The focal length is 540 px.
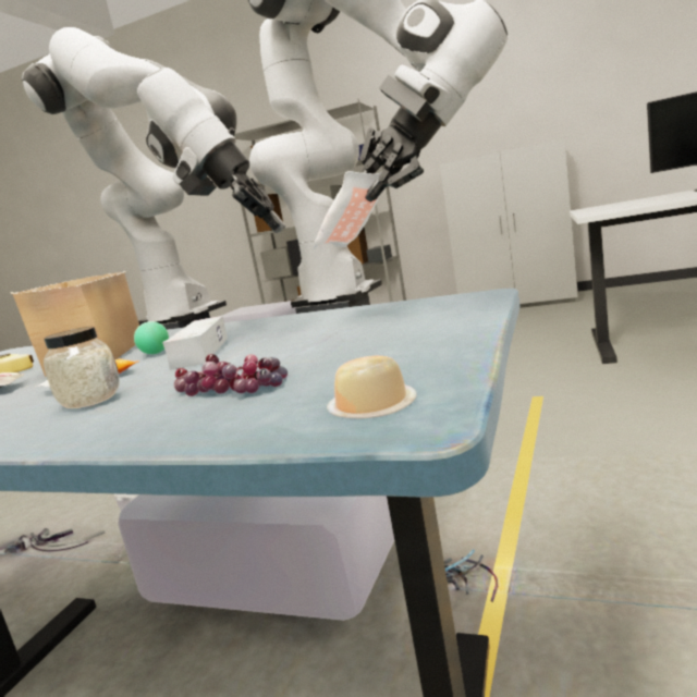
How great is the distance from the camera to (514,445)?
2.051 m

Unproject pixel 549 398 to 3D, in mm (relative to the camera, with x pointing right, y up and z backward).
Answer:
(900, -222, -2439)

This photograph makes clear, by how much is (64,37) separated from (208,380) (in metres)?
0.874

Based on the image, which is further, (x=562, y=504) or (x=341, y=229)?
(x=562, y=504)

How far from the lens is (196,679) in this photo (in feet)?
4.041

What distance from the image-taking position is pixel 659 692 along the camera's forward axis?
0.999m

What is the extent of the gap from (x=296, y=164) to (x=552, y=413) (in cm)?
158.2

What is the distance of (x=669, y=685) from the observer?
1008 mm

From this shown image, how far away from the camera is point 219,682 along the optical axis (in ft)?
3.971

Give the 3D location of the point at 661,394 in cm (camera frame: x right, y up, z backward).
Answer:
(129.6, -19.2, -225.4)

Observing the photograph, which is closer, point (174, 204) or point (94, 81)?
point (94, 81)

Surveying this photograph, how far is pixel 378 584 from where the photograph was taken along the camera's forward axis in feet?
4.696

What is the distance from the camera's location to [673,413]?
2.072 meters

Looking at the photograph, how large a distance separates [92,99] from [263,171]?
366 millimetres

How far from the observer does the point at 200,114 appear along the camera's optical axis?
3.115ft

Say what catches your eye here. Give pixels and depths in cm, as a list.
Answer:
- dark red grapes [216, 373]: 68.7 cm
- jar [64, 368]: 71.7 cm
- long white box [191, 343]: 87.4 cm
- green ball [151, 331]: 101.4 cm

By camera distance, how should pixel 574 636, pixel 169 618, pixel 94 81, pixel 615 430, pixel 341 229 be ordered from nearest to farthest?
pixel 341 229 < pixel 94 81 < pixel 574 636 < pixel 169 618 < pixel 615 430

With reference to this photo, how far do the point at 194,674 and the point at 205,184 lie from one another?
3.542 ft
